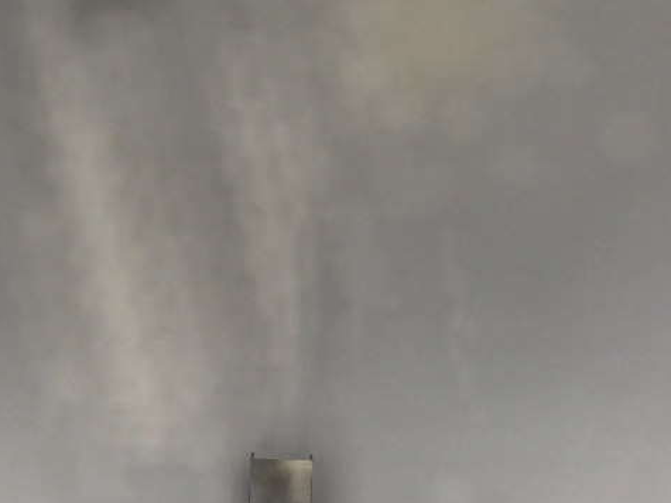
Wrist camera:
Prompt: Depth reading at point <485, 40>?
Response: approx. 13.4cm

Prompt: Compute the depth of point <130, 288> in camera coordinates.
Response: approx. 13.0cm

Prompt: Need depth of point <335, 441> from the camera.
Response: approx. 13.1cm

